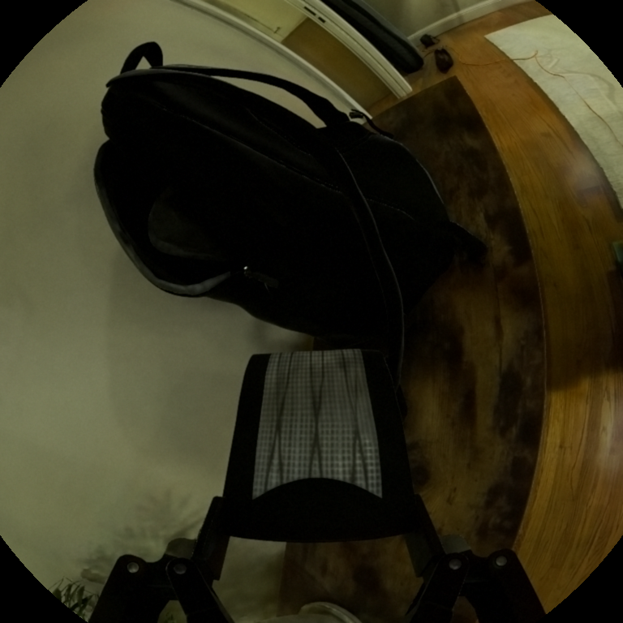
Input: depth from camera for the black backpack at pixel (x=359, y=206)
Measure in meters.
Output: ~0.204 m
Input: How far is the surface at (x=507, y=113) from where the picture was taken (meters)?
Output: ~0.881 m
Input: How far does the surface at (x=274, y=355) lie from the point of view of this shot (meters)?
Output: ~0.163 m
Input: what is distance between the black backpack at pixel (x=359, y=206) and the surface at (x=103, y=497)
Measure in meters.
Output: ~0.461 m
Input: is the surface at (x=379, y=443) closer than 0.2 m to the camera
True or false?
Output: true
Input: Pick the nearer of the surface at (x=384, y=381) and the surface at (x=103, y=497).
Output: the surface at (x=384, y=381)
